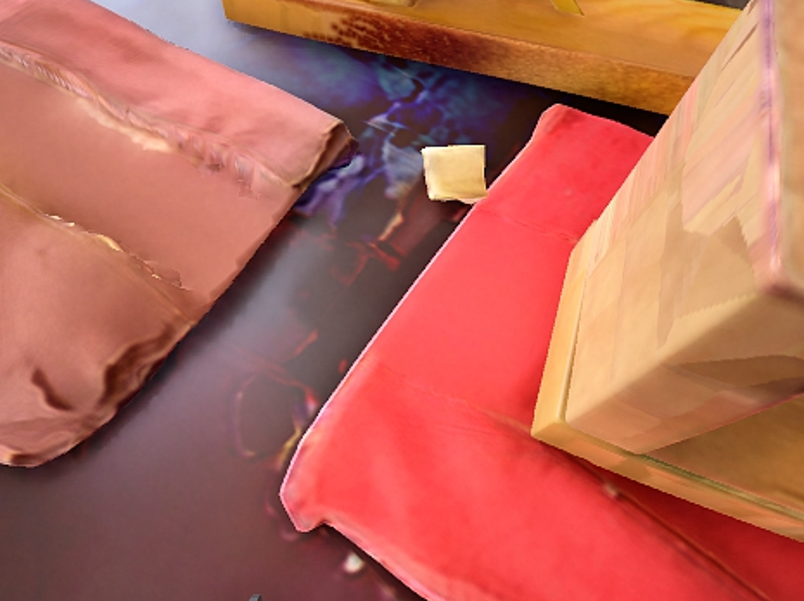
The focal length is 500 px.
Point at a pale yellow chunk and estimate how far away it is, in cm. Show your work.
Location: (450, 171)
Opposite edges: (425, 177), (483, 172)
Size in pixels = sqrt((483 - 425)**2 + (177 - 172)**2) = 58 px
True size ~ 1.9 cm
Depth = focal length * true size / size in pixels = 500 * 1.9 / 58 = 16.4 cm
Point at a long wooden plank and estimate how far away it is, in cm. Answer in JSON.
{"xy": [400, 16], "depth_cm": 18.2}
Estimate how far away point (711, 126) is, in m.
0.081
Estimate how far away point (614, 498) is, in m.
0.118
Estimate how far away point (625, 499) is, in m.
0.118
